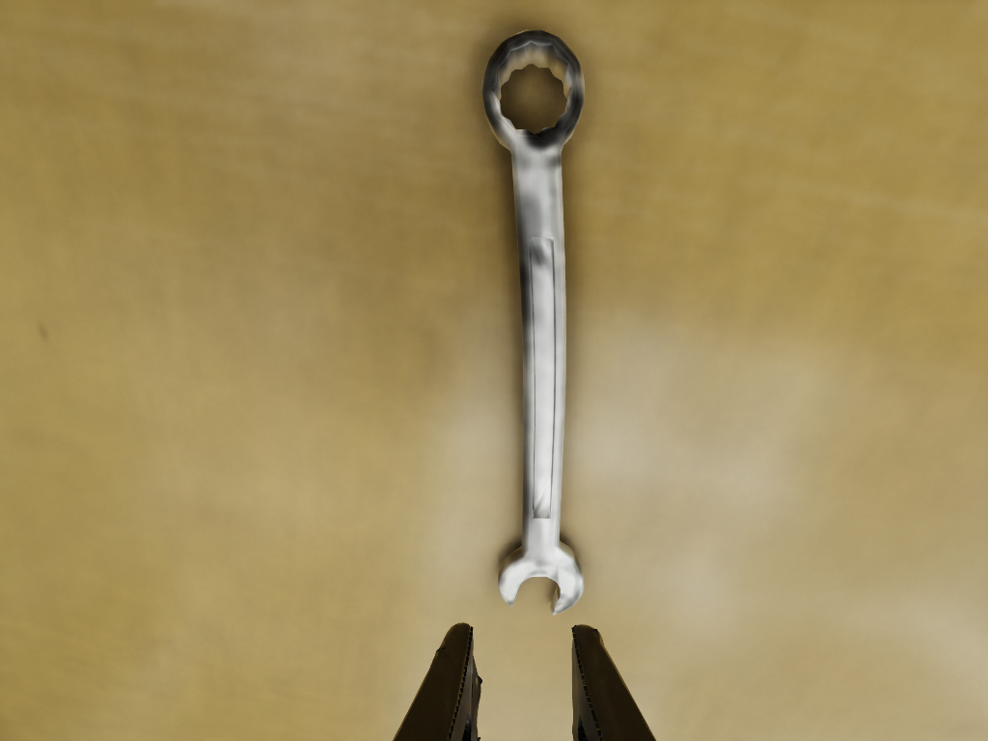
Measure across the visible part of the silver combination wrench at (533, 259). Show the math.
Real size ≈ 15.6 cm
Edges: (533, 30), (533, 576)
Size in pixels = 576 − 30 = 546 px
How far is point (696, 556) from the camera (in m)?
0.153
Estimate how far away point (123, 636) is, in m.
0.185
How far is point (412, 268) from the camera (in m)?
0.121
